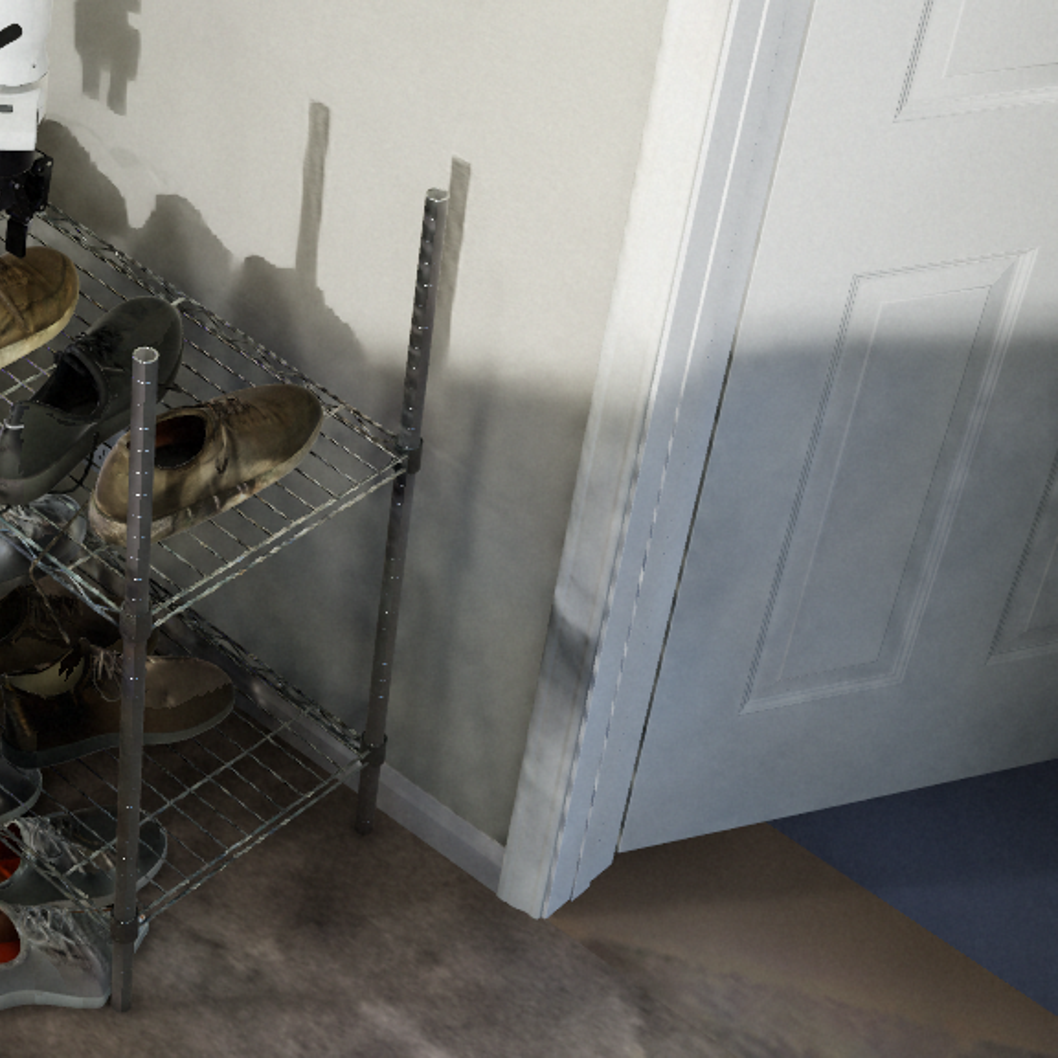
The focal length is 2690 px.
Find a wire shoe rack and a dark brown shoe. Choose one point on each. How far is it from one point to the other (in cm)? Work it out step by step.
Wire shoe rack: pixel (397, 535), depth ≈ 280.0 cm
Dark brown shoe: pixel (54, 719), depth ≈ 290.9 cm
Offset across the image ≈ 42.0 cm
Depth offset = 290.9 − 280.0 = 10.9 cm
Straight-line distance = √(offset across the image² + depth offset²) = √(42.0² + 10.9²) = 43.4 cm
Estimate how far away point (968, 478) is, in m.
2.881
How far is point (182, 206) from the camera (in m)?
2.912
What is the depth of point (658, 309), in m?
2.483
